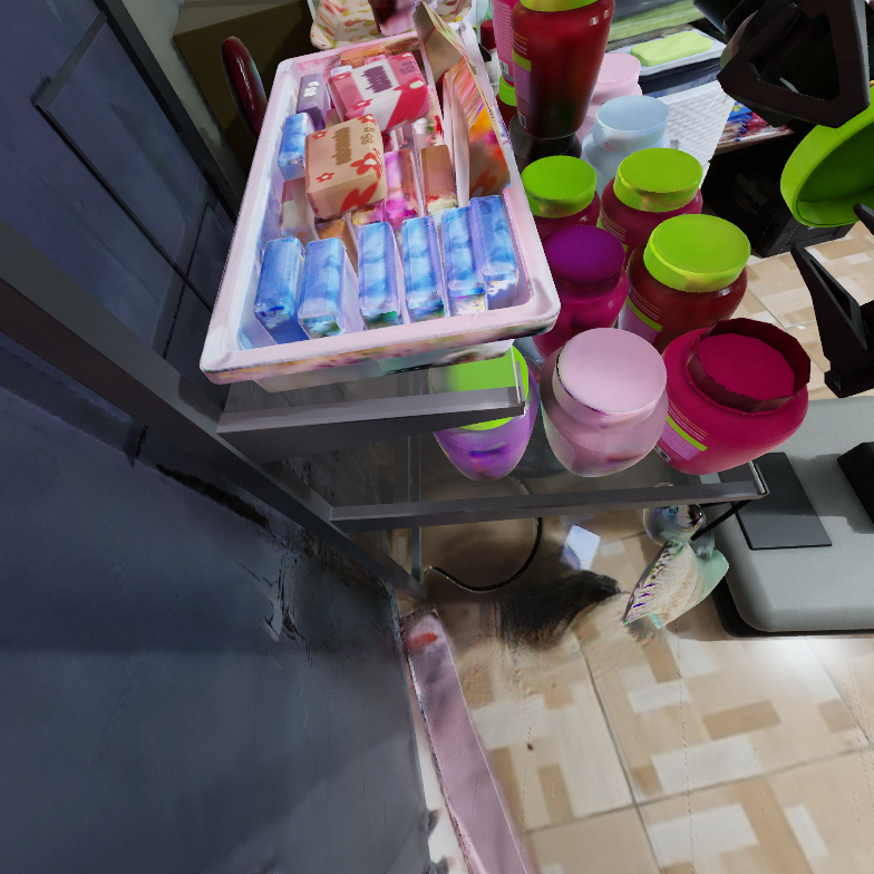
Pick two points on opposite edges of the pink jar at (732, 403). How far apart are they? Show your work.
Actual size ≈ 13.4 cm
Edge pixels: (727, 469), (740, 317)
Apparent size = √((740 - 727)² + (469 - 317)²) = 153 px
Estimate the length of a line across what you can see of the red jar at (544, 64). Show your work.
Actual size ≈ 9.7 cm
Edge pixels: (512, 66), (601, 63)
Apparent size = √((601 - 512)² + (66 - 63)²) = 89 px
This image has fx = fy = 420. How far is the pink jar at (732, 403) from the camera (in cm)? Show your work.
Distance from the camera = focal length × actual size / apparent size = 420 × 13.4 / 153 = 36.8 cm
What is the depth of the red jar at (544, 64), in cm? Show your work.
Distance from the camera = focal length × actual size / apparent size = 420 × 9.7 / 89 = 45.8 cm
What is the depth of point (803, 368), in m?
0.333
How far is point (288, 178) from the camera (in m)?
0.347
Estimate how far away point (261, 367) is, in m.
0.235
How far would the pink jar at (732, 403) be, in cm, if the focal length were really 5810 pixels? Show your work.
Distance from the camera = focal length × actual size / apparent size = 5810 × 13.4 / 153 = 508.8 cm
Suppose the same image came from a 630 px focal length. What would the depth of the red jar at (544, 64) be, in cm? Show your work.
Distance from the camera = focal length × actual size / apparent size = 630 × 9.7 / 89 = 68.7 cm
